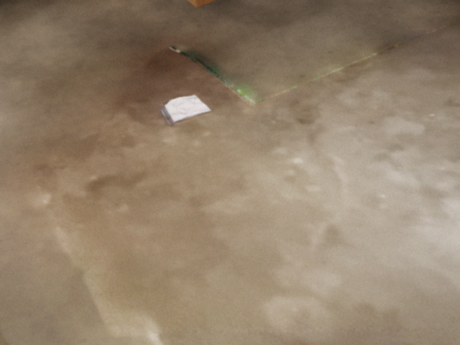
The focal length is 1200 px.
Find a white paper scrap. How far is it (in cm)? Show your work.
Position in the image: (186, 108)
Edges: (167, 112), (202, 102)
Size in pixels = √((202 - 167)² + (112 - 102)²) = 36 px
Real size ≈ 6.0 cm
Depth = focal length × real size / size in pixels = 1200 × 6.0 / 36 = 200.0 cm
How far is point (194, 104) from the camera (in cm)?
191.6
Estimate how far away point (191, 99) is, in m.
1.92
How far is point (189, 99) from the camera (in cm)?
192.3
